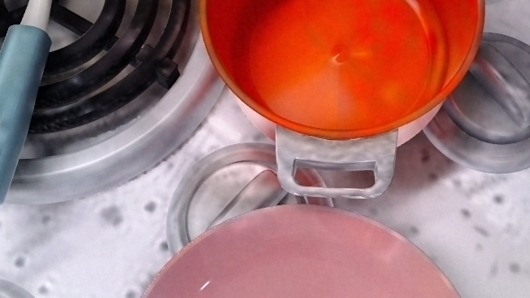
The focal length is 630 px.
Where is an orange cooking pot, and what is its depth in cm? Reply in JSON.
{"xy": [338, 18], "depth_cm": 22.9}
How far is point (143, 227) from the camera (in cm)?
20.6
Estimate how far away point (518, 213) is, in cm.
21.1
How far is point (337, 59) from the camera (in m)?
0.22
